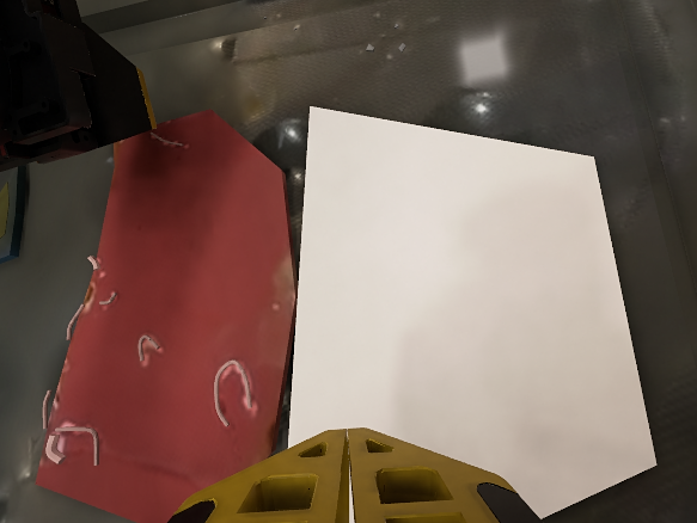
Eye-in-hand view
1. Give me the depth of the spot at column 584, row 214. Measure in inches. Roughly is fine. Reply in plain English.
The spot at column 584, row 214 has a depth from the camera of 7 in.
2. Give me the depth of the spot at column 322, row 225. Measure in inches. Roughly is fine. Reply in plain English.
The spot at column 322, row 225 has a depth from the camera of 8 in.
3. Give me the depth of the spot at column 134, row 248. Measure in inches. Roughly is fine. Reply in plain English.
The spot at column 134, row 248 has a depth from the camera of 9 in.
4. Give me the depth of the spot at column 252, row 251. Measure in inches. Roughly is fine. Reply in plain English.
The spot at column 252, row 251 has a depth from the camera of 8 in.
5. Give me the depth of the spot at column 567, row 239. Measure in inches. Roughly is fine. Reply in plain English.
The spot at column 567, row 239 has a depth from the camera of 7 in.
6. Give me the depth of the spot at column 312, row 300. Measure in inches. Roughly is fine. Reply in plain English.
The spot at column 312, row 300 has a depth from the camera of 7 in.
